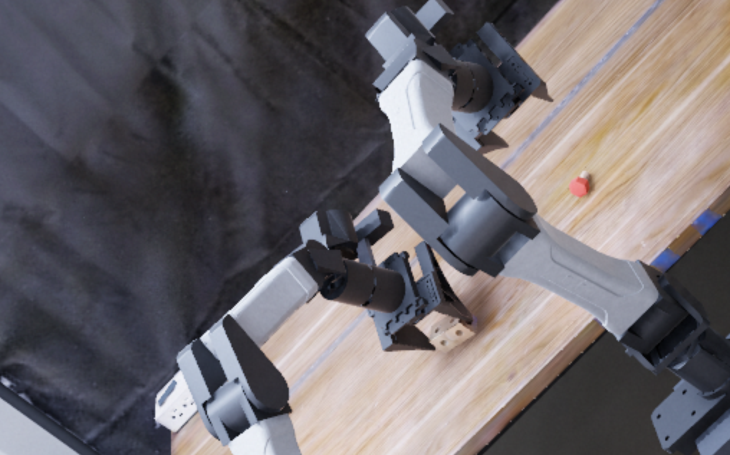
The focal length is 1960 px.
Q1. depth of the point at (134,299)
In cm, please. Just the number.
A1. 322

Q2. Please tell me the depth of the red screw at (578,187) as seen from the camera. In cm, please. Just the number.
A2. 257

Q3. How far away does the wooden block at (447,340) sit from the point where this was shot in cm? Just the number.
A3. 262

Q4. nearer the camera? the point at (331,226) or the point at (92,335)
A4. point at (331,226)

